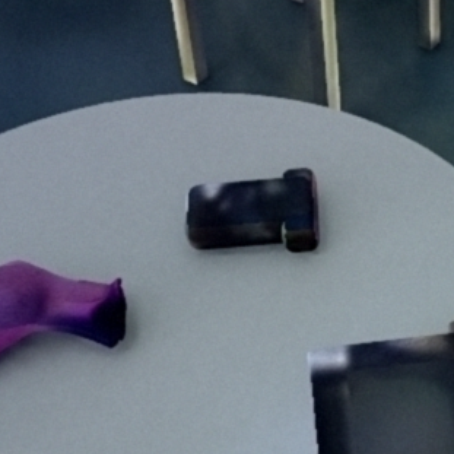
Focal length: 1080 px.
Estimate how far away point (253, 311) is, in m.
0.69
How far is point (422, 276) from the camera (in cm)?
70.0
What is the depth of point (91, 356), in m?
0.67
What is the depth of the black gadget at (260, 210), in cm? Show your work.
Actual size ~ 8.8 cm
Opposite edges: (185, 210), (317, 210)
Size in the image = 317 - 185 = 132 px
Depth = focal length * actual size / size in the image = 1080 * 8.8 / 132 = 72.0 cm
